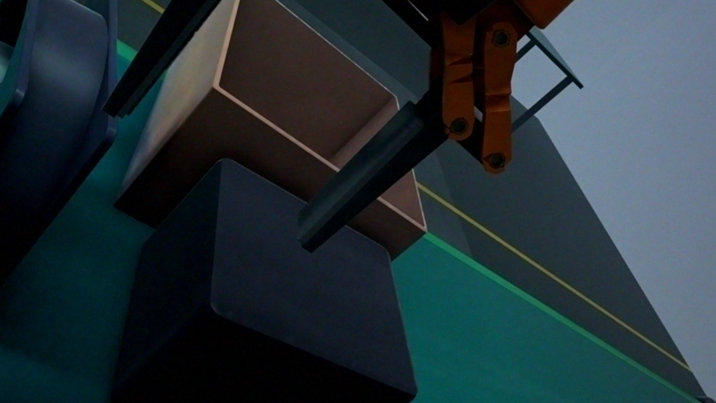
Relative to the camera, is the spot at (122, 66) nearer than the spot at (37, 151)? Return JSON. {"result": false}
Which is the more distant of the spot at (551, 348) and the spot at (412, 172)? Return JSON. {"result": "spot at (551, 348)"}
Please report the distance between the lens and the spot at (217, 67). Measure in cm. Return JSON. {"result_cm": 37.4}
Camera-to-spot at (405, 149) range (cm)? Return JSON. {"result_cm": 20.8}
